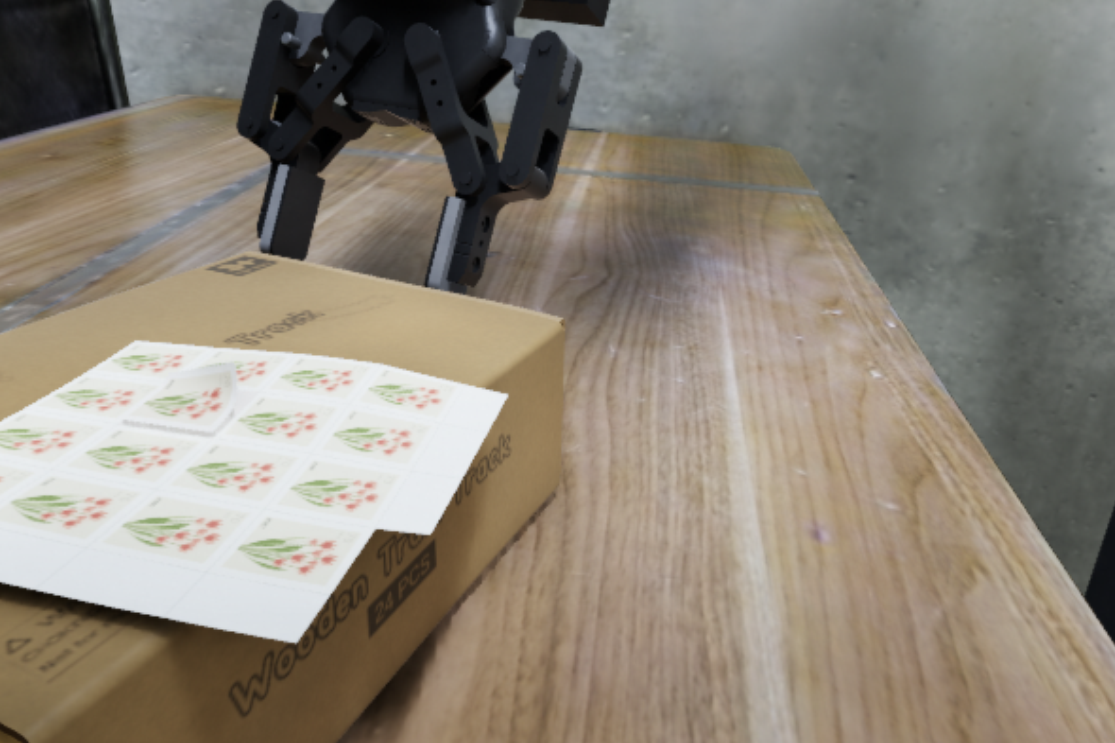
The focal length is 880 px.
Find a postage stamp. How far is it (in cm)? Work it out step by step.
Location: (199, 392)
Edges: (128, 409), (237, 393)
Span in pixels = sqrt((237 - 128)^2 + (409 - 393)^2) = 110 px
Physical span: about 2.6 cm
Distance = focal length * physical span / span in pixels = 880 * 2.6 / 110 = 20.8 cm
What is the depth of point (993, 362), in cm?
111.4
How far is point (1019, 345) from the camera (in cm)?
110.4
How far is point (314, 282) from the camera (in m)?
0.326
